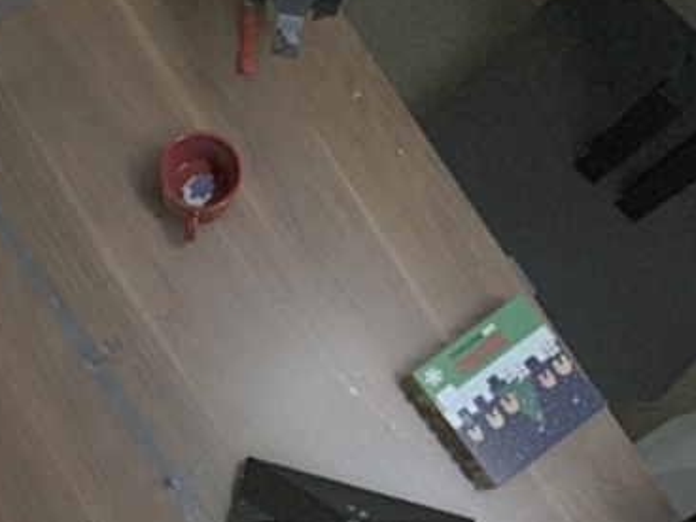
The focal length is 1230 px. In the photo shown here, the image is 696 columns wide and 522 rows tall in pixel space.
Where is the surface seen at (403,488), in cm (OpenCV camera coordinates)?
(6.2, 25.7, 138.7)

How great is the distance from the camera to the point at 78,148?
141.7cm

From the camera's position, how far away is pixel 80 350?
53.62 inches

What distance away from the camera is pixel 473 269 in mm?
1461

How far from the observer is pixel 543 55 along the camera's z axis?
2.231 m

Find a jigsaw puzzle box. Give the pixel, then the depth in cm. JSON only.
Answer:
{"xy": [511, 377], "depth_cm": 138.0}

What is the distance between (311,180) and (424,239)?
0.149 meters

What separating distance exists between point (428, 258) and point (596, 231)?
78.7 centimetres

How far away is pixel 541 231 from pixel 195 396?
3.107 ft

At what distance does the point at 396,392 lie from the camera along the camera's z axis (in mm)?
1411

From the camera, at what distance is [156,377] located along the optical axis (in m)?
1.369

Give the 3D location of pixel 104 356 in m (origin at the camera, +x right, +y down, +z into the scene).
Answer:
(-0.275, 0.108, 1.365)

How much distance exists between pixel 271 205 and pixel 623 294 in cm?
90.8

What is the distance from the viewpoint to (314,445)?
1381 mm

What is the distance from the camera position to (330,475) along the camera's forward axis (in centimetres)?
137.6

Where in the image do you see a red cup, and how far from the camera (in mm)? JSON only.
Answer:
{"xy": [191, 156], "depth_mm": 1416}
